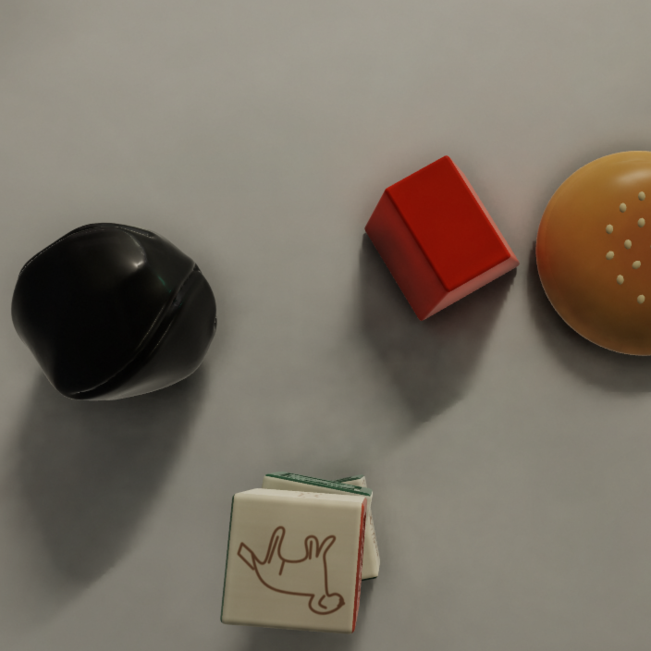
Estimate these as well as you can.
more distant of the point at column 104, row 244 / the point at column 179, row 408 ... the point at column 179, row 408
distance from camera to the red block at column 431, row 233 ... 25.3cm
Euclidean distance the point at column 91, row 350 to the red block at column 431, row 233 ... 10.8cm
measured depth of the point at column 91, row 350 ... 23.6cm
the point at column 555, row 428 distance from viewpoint ... 27.3cm
the point at column 388, row 571 distance from lens ... 27.1cm
estimated depth of the point at column 646, row 346 ... 26.3cm
